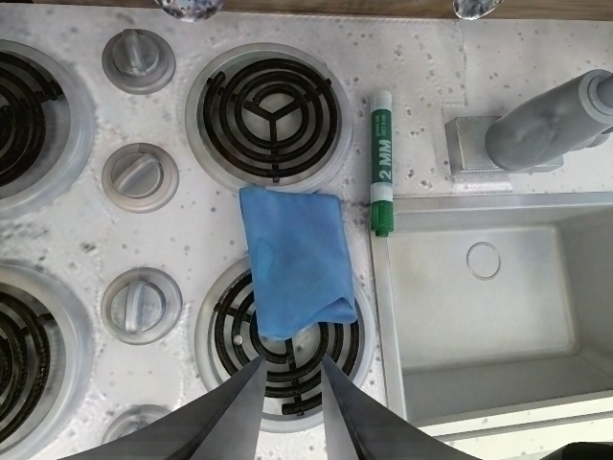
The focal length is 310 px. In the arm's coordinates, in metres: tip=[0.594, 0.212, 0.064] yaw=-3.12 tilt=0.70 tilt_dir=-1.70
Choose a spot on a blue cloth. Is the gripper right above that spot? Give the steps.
Blue cloth: pixel (297, 226)
Spot straight below the gripper: (283, 328)
Offset right in the image: about 0.011 m
Offset up in the image: about 0.068 m
Image right, in the arm's axes = (cos(yaw), sin(yaw)) = (cos(-3.12), sin(-3.12)) = (-1.000, -0.022)
Image up, in the arm's axes = (-sin(yaw), cos(yaw)) = (0.022, -1.000)
Move = offset right * image right + offset up * image up = 0.011 * (-1.000, -0.022) + 0.068 * (0.022, -1.000) = (-0.010, -0.068) m
Target = tip + move = (0.594, 0.212) + (-0.010, -0.068) = (0.584, 0.144) m
Length of the move = sqrt((-0.010)^2 + (-0.068)^2) = 0.069 m
Lined up (within 0.02 m)? 0.069 >= 0.02, so no
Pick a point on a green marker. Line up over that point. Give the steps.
Green marker: pixel (382, 177)
Spot straight below the gripper: (283, 328)
Offset right in the image: about 0.077 m
Offset up in the image: about 0.107 m
Image right, in the arm's axes = (cos(yaw), sin(yaw)) = (cos(-3.12), sin(-3.12)) = (-1.000, -0.022)
Image up, in the arm's axes = (-sin(yaw), cos(yaw)) = (0.022, -1.000)
Move = offset right * image right + offset up * image up = 0.077 * (-1.000, -0.022) + 0.107 * (0.022, -1.000) = (-0.075, -0.109) m
Target = tip + move = (0.594, 0.212) + (-0.075, -0.109) = (0.519, 0.103) m
Length of the move = sqrt((-0.075)^2 + (-0.109)^2) = 0.132 m
Lined up before the move (within 0.02 m)? 0.132 >= 0.02, so no
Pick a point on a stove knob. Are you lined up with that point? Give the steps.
Stove knob: pixel (139, 183)
Spot straight below the gripper: (283, 328)
Offset right in the image: about -0.103 m
Offset up in the image: about 0.098 m
Image right, in the arm's axes = (cos(yaw), sin(yaw)) = (cos(-3.12), sin(-3.12)) = (-1.000, -0.022)
Image up, in the arm's axes = (-sin(yaw), cos(yaw)) = (0.022, -1.000)
Move = offset right * image right + offset up * image up = -0.103 * (-1.000, -0.022) + 0.098 * (0.022, -1.000) = (0.105, -0.096) m
Target = tip + move = (0.594, 0.212) + (0.105, -0.096) = (0.699, 0.116) m
Length of the move = sqrt(0.105^2 + (-0.096)^2) = 0.142 m
Lined up (within 0.02 m)? 0.142 >= 0.02, so no
